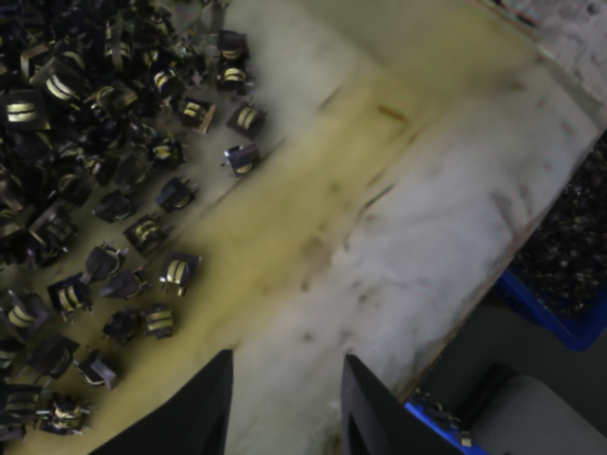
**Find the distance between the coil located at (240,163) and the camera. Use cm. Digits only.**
18.5

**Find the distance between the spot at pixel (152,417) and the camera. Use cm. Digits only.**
7.0

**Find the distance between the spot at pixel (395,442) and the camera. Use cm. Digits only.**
6.6

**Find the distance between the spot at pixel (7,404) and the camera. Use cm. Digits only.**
15.5

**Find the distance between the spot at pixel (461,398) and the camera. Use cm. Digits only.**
86.3

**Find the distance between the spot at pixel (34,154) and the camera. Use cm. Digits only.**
16.7

